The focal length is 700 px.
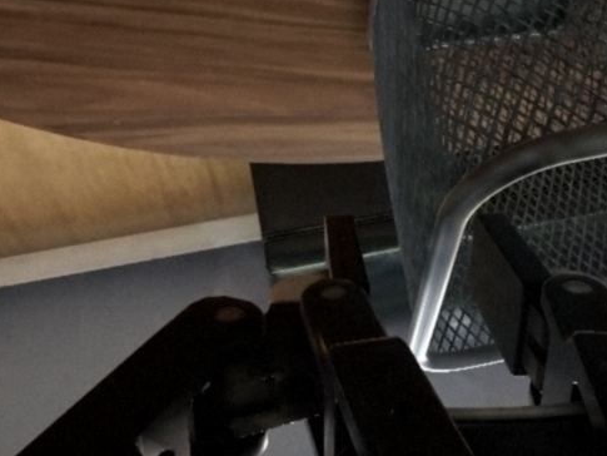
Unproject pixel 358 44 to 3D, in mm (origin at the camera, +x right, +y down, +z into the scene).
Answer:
(19, -62, 237)

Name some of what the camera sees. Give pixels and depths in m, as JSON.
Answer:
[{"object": "mesh basket", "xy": [433, 209], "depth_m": 0.141}]

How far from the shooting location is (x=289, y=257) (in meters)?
1.530

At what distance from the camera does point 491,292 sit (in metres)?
0.154

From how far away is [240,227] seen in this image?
2.101 metres

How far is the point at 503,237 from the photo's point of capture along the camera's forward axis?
0.152 meters

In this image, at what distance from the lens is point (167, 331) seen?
0.114m

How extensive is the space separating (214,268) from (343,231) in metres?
1.919

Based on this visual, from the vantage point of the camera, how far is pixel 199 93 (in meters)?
0.246

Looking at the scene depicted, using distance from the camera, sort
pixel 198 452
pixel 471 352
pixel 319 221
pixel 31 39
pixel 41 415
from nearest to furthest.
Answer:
pixel 198 452
pixel 471 352
pixel 31 39
pixel 319 221
pixel 41 415

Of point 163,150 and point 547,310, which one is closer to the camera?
point 547,310

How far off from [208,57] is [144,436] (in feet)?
0.528

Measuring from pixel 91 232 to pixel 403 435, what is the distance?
206.8cm

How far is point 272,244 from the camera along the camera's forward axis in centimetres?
154.7

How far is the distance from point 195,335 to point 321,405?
0.028 meters

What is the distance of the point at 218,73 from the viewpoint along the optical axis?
0.782ft

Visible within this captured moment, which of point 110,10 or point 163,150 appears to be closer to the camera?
point 110,10

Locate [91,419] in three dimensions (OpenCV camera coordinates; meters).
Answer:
(-0.028, 0.025, 0.095)
